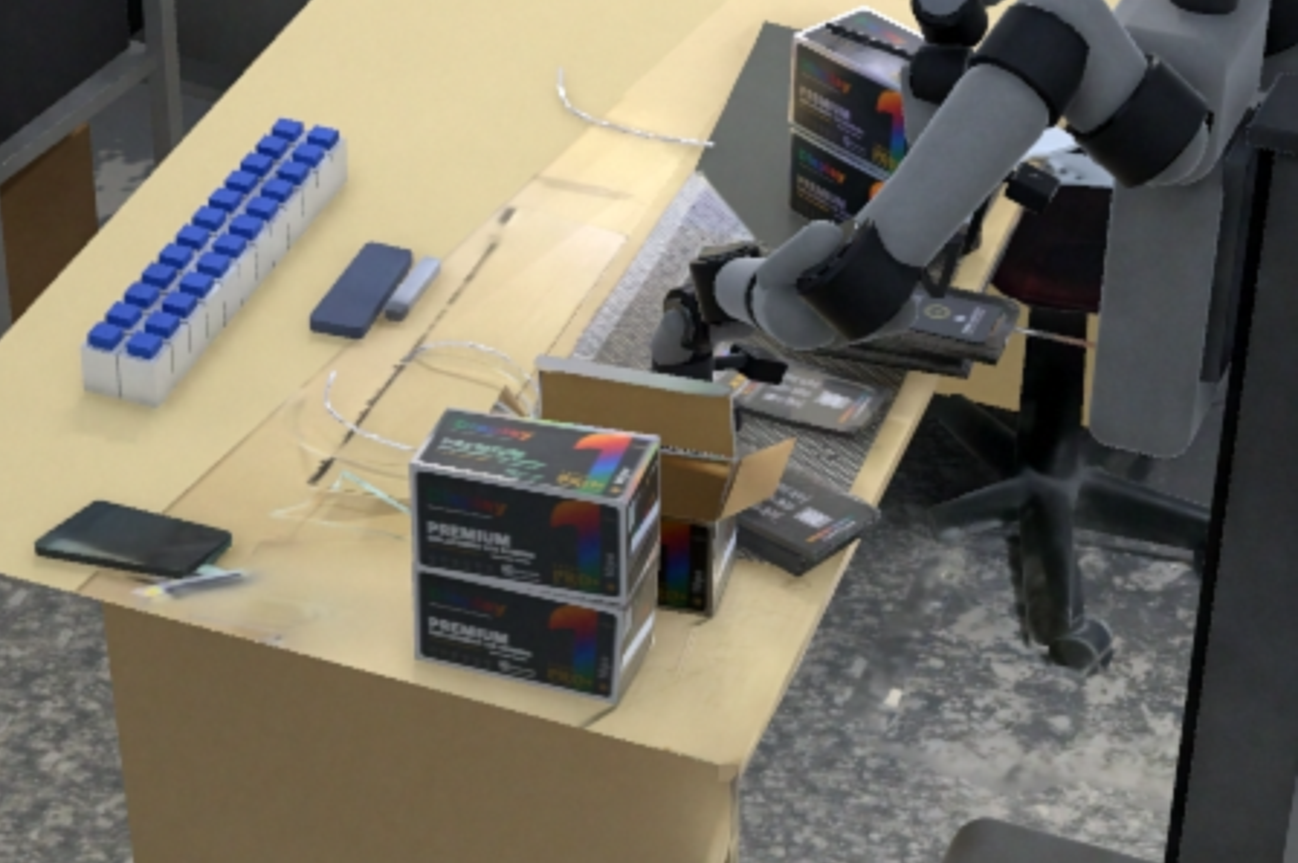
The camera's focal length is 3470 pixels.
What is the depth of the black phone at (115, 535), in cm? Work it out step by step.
True size ~ 15.3 cm
Endpoints: (58, 526), (220, 553)
Size in pixels = sqrt((220 - 58)**2 + (553 - 526)**2) = 164 px
Depth = focal length * true size / size in pixels = 3470 * 15.3 / 164 = 323.7 cm
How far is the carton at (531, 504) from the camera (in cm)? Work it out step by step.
True size ~ 22.1 cm
Endpoints: (408, 487), (660, 522)
Size in pixels = sqrt((660 - 408)**2 + (522 - 487)**2) = 254 px
Depth = focal length * true size / size in pixels = 3470 * 22.1 / 254 = 301.9 cm
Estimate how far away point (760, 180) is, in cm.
370.1
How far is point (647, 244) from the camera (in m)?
3.590
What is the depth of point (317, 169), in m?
3.620
